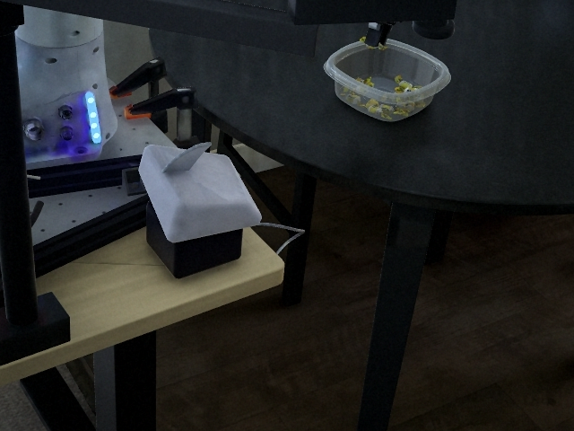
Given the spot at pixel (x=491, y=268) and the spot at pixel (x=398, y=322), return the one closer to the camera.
The spot at pixel (x=398, y=322) is nearer the lens.
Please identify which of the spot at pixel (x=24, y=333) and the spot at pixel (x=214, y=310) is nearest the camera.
The spot at pixel (x=24, y=333) is the nearer one.
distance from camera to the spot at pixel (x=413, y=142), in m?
Its depth is about 1.58m.
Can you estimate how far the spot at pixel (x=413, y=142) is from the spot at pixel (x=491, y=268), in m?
Close to 1.06m.
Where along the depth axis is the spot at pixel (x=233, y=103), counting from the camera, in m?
The spot at pixel (x=233, y=103) sits about 1.63m away.
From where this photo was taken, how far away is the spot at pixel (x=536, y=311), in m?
Around 2.45m.
